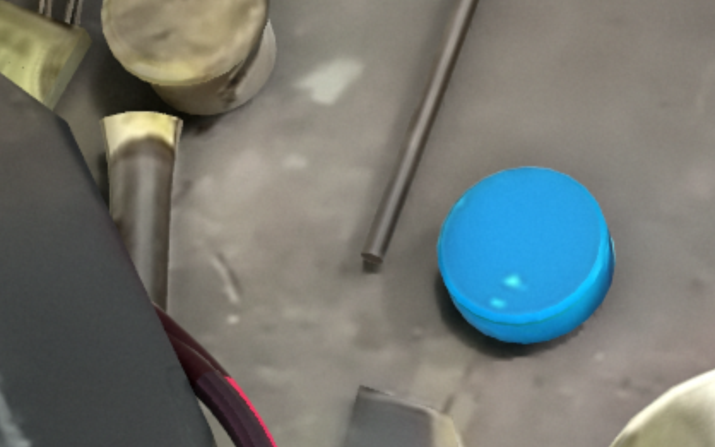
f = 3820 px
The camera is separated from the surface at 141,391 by 26.4 inches.
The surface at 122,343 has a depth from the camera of 26.6 inches.
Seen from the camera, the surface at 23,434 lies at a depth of 26.3 inches.
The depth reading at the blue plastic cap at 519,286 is 27.3 inches.
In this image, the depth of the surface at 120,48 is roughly 28.4 inches.
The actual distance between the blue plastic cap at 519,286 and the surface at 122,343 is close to 2.9 inches.
